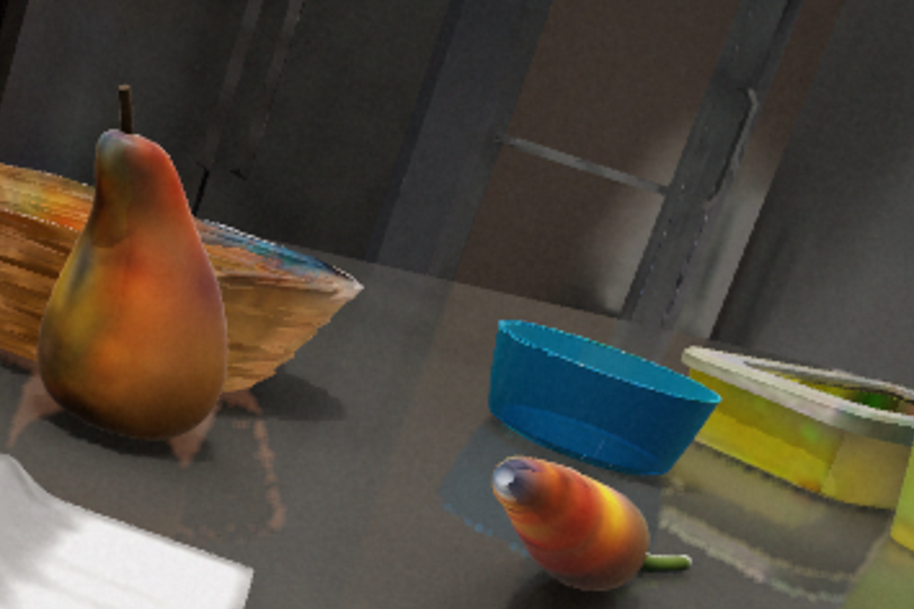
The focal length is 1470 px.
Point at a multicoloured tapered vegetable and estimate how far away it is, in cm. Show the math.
Position in the image: (597, 543)
Edges: (543, 569), (617, 493)
Size in pixels = √((617 - 543)² + (569 - 493)²) = 106 px
Real size ≈ 3.3 cm
Distance = focal length · real size / size in pixels = 1470 · 3.3 / 106 = 45.8 cm
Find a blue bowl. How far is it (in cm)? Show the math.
Position in the image: (566, 398)
Edges: (490, 369), (693, 436)
Size in pixels = √((693 - 490)² + (436 - 369)²) = 214 px
Real size ≈ 10.5 cm
Distance = focal length · real size / size in pixels = 1470 · 10.5 / 214 = 72.1 cm
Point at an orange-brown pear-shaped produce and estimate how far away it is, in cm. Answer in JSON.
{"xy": [156, 334], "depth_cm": 48.1}
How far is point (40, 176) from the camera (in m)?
0.672
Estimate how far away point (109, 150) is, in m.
0.469
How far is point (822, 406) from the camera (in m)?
0.827
